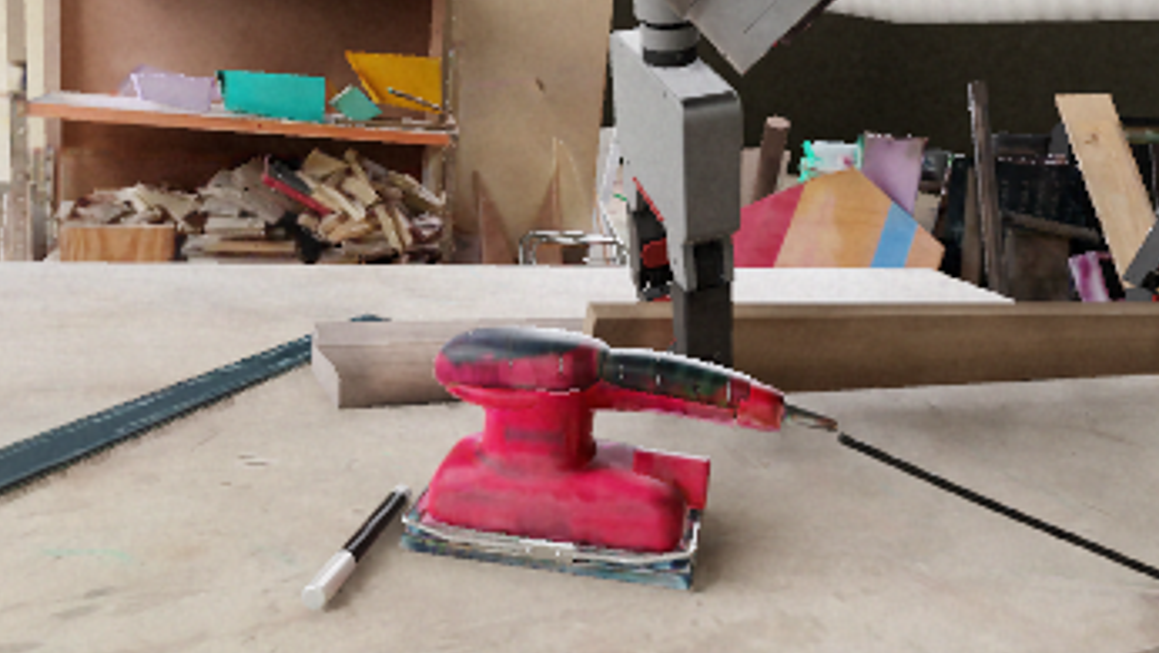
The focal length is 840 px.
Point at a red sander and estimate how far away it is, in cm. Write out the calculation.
Pixel: (510, 500)
Edges: (603, 578), (638, 348)
Span in the image = √((638 - 603)² + (578 - 348)²) = 233 px
True span ≈ 14.6 cm
Depth = focal length · true span / span in the image = 840 · 14.6 / 233 = 52.6 cm
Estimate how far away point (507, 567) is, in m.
0.539
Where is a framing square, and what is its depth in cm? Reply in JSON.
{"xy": [85, 437], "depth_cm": 63.4}
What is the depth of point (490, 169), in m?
2.599
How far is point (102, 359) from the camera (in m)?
0.787
